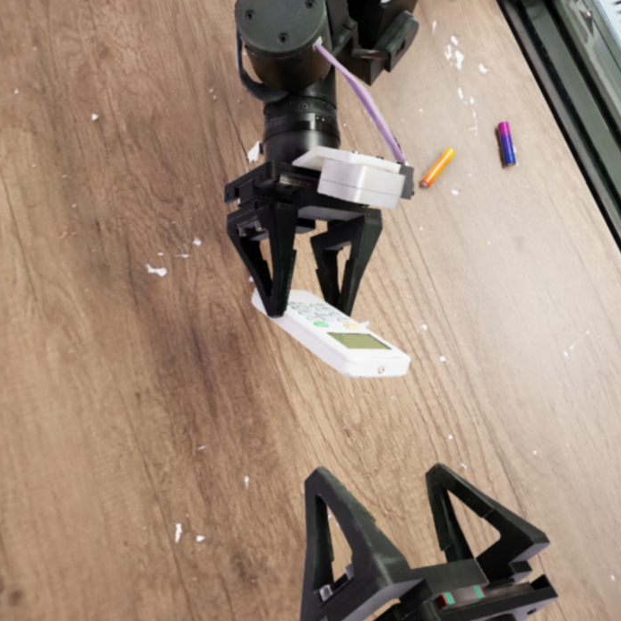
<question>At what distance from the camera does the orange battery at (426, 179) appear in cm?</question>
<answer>61.7</answer>
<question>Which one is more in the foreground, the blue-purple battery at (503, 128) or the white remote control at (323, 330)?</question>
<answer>white remote control</answer>
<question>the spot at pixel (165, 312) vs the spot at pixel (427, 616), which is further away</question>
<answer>spot at pixel (165, 312)</answer>
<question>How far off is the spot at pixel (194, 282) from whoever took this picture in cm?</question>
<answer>60.8</answer>
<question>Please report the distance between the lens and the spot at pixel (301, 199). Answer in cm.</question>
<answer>45.1</answer>
